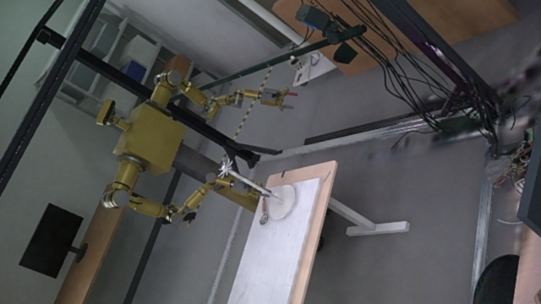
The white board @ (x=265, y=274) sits 2.78 m from the camera.
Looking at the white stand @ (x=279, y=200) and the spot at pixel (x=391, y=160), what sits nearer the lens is the white stand @ (x=279, y=200).
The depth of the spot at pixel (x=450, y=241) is 2.76 m.
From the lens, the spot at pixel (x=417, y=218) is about 3.01 m away.
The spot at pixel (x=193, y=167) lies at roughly 3.13 m from the camera.
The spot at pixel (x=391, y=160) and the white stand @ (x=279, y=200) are 0.89 m apart.
